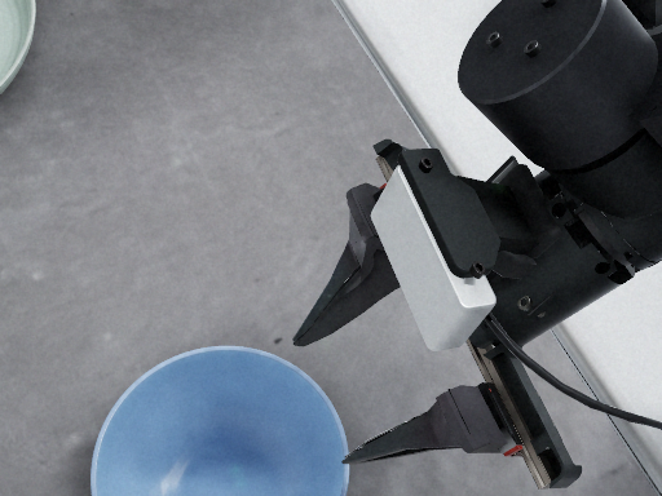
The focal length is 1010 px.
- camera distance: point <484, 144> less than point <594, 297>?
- no
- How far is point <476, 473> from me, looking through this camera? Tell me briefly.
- In camera coordinates, point <476, 473> has a depth of 58.9 cm.
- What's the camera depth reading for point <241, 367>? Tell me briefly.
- Looking through the camera, point <241, 367> is about 57.4 cm away.
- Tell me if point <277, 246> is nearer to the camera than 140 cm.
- yes
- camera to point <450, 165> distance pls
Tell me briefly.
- The camera sees point <450, 165> at a depth of 68.6 cm.
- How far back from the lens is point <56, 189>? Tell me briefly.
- Point <56, 189> appears at a camera distance of 67.4 cm.
